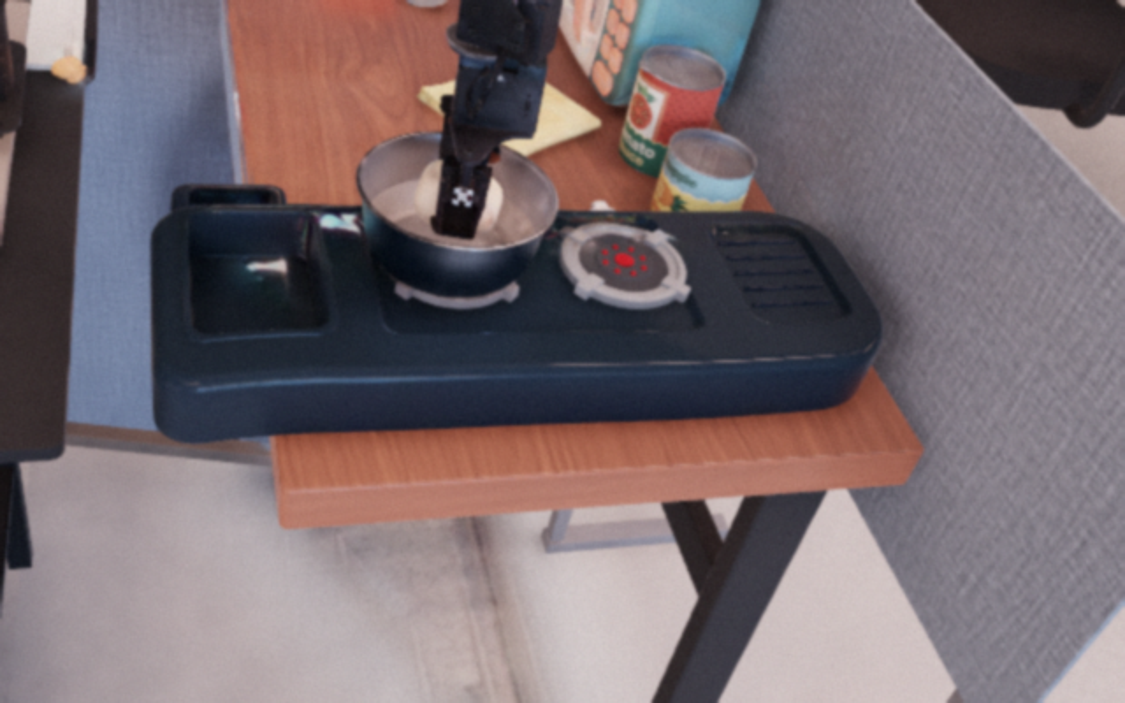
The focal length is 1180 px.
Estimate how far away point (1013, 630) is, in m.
0.685
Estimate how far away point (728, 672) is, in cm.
96.8
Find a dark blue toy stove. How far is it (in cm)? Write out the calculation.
Pixel: (732, 289)
Opposite edges: (151, 314), (875, 303)
Size in pixels = √((875 − 151)² + (314 − 303)²) = 724 px
True size ≈ 44.5 cm
Depth = focal length × true size / size in pixels = 1180 × 44.5 / 724 = 72.5 cm
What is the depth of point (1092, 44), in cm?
195.3
